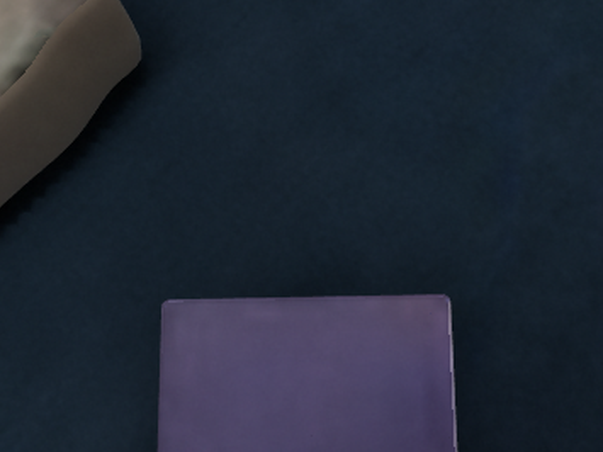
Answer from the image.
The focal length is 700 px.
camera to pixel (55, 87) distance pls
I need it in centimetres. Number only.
16.7
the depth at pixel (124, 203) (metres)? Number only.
0.186
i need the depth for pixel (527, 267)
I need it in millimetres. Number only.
173
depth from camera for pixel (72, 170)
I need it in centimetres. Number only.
19.0
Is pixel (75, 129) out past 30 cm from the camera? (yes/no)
no
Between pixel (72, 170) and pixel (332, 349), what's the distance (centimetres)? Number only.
10.1
